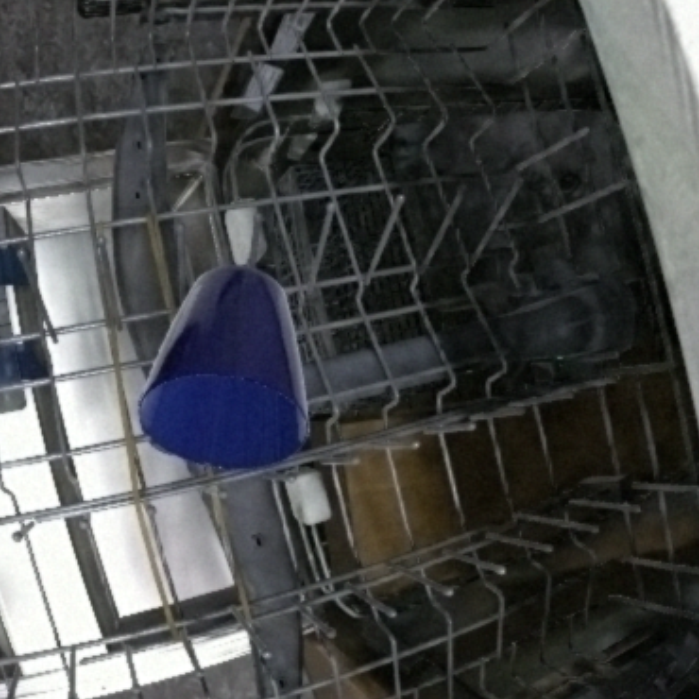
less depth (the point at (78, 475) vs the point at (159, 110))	The point at (159, 110).
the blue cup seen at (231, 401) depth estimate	36.0 cm.
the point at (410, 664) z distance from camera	60.1 cm.
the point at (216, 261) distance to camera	74.4 cm.
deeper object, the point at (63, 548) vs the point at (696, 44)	The point at (63, 548).
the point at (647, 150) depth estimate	15.1 cm.
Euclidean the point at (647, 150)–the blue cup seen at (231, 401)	25.8 cm.
